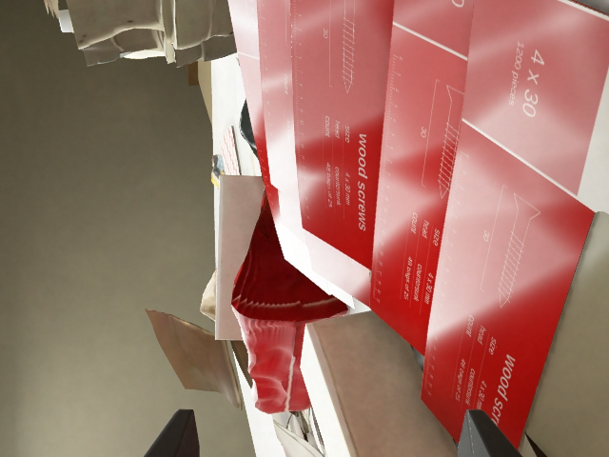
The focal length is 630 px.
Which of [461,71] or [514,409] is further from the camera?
[514,409]

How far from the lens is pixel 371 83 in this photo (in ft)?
1.29

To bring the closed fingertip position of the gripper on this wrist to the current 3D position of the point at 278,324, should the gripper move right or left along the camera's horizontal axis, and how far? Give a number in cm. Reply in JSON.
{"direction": "left", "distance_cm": 3.4}

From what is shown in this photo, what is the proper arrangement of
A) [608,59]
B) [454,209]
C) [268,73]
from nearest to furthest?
[608,59] → [454,209] → [268,73]

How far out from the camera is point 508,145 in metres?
0.30

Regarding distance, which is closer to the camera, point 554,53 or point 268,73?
point 554,53

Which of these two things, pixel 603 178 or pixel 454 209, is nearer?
pixel 603 178

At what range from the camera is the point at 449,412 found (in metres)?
0.43

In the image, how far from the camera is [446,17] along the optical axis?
0.31 m

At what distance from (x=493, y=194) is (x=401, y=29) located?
4.14 inches

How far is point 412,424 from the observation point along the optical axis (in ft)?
1.62

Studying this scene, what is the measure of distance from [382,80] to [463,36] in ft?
0.27

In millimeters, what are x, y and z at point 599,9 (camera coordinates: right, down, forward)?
(110, -82, 233)

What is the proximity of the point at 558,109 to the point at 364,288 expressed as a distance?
283mm

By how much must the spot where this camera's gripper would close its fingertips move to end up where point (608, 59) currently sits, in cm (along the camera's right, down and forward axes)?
(10.7, -10.1, 10.6)

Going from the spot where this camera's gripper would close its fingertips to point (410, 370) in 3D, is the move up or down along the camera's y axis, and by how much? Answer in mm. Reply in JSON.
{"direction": "down", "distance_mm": 81}

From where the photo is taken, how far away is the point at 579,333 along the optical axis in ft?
0.96

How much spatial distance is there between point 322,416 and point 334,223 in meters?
0.17

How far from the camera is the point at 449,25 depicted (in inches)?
12.33

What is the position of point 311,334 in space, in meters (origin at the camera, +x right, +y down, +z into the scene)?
(0.006, 0.092, 0.543)

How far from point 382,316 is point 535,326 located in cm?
18.2

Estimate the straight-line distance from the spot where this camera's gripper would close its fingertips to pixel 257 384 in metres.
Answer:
0.78

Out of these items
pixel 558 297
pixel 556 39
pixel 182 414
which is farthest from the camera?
pixel 558 297

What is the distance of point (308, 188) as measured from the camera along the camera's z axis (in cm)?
50.0

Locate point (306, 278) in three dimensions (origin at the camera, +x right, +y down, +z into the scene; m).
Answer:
(0.003, 0.059, 0.734)

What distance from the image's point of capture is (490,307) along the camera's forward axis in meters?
0.35

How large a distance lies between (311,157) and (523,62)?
0.23 metres
